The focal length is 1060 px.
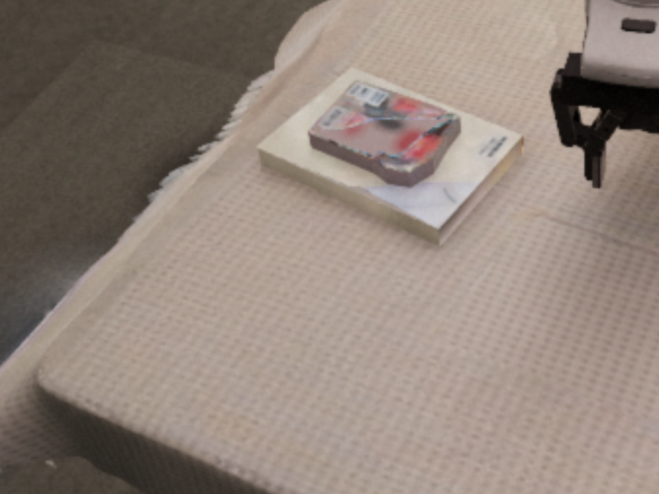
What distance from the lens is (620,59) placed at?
2.148ft

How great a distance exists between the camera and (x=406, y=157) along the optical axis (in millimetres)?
941

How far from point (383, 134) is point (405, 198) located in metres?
0.067

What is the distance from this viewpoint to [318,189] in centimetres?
99.4

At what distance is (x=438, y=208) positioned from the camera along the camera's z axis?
36.54 inches

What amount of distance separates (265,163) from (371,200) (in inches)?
5.12

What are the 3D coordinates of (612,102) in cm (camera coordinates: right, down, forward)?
(18.7, -9.5, 69.0)

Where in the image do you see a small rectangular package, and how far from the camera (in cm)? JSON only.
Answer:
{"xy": [383, 128], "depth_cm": 97.0}

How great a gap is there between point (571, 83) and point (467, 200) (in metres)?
0.261

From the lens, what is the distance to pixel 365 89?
39.73 inches

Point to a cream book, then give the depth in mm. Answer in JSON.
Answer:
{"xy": [442, 198], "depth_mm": 935}

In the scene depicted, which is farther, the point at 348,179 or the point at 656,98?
the point at 348,179

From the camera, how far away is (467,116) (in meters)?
1.002

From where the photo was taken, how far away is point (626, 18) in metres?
0.664

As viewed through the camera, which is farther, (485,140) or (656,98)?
(485,140)

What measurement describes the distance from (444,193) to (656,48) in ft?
1.034

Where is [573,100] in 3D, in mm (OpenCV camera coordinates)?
(164, -98, 701)

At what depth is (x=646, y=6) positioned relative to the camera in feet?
2.180
